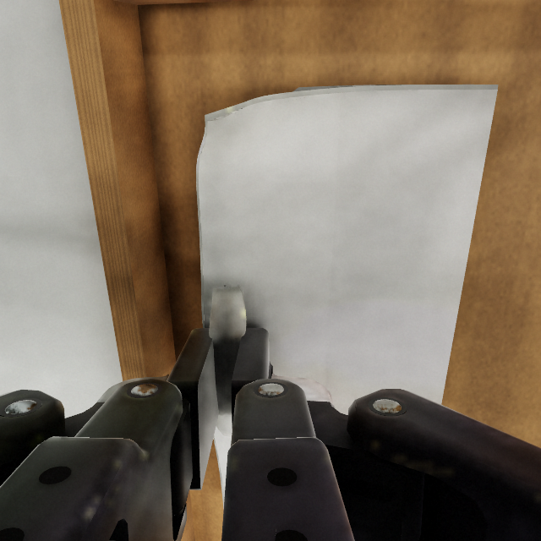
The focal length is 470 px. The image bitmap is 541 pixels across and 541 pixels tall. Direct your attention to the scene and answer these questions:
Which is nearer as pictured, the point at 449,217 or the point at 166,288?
the point at 449,217

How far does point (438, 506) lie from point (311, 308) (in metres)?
0.06

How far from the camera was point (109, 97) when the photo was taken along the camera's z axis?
10.1 cm

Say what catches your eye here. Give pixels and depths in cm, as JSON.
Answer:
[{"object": "wooden tray", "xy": [102, 28], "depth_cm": 9.6}]

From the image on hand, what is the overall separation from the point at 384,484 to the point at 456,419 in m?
0.01

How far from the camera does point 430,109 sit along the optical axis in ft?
0.31

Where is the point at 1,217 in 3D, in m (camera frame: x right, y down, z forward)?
(-0.088, -0.017, 0.154)

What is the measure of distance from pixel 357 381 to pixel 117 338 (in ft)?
0.22

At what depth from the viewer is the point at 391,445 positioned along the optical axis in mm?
66

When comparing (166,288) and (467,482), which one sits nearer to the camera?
(467,482)

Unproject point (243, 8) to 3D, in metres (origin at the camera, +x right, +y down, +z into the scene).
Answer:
(-0.006, -0.057, 0.102)

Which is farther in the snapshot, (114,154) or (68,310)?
(68,310)

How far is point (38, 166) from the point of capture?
14.2 cm

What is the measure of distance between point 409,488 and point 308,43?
88 millimetres

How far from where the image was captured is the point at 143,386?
7.9 cm

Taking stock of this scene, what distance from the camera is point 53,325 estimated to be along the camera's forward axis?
0.17 m

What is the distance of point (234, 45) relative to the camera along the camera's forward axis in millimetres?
105

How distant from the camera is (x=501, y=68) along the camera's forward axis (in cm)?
9.3
